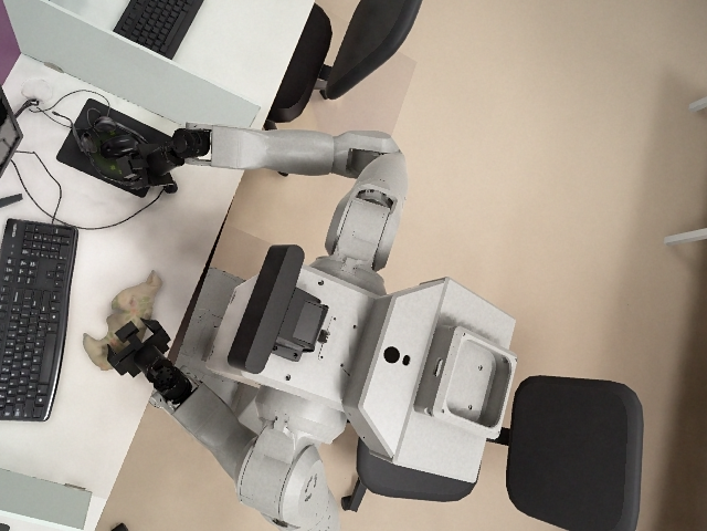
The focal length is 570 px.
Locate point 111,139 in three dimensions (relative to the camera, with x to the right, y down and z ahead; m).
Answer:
(-0.596, -0.308, 1.395)

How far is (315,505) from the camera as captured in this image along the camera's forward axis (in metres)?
0.93

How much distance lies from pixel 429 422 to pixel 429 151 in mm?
2020

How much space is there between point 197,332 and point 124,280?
573 millimetres

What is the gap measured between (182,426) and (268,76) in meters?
0.97

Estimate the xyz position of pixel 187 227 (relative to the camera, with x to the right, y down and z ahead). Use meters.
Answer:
(-0.428, -0.098, 1.461)

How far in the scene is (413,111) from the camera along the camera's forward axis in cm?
265.3

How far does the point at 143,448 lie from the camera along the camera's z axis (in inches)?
80.08

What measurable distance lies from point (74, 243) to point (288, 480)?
0.84 m

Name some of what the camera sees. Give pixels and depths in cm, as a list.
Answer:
- black headset [86,139]: 135.3 cm
- black keyboard [38,331]: 128.6 cm
- office chair [558,453]: 172.0 cm

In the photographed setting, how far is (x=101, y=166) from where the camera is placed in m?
1.40

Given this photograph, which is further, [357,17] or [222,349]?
[357,17]

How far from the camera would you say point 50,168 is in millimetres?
1362

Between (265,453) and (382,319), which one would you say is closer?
(382,319)

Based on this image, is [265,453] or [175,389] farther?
[175,389]

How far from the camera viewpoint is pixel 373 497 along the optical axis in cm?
232.5

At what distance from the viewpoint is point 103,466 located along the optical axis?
1.32 meters

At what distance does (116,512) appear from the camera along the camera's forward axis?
6.481 ft
